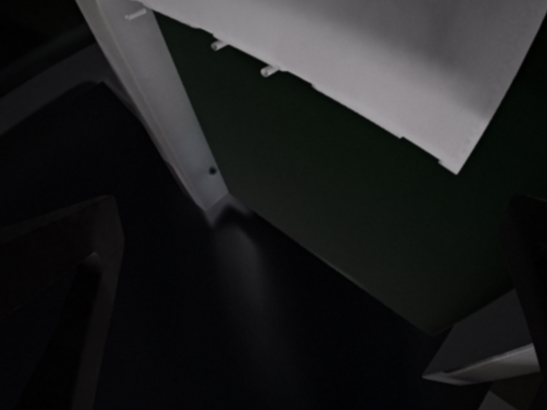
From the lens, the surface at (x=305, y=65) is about 15.5 cm away.
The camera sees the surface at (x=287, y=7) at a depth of 14.0 cm.
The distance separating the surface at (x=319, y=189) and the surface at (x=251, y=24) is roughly 19.0 cm.
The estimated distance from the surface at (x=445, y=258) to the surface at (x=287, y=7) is 21.3 cm.
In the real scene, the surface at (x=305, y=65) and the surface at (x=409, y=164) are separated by 9.7 cm, point to point.
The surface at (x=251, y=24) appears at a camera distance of 15.9 cm.
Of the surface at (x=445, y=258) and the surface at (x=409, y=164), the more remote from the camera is the surface at (x=445, y=258).
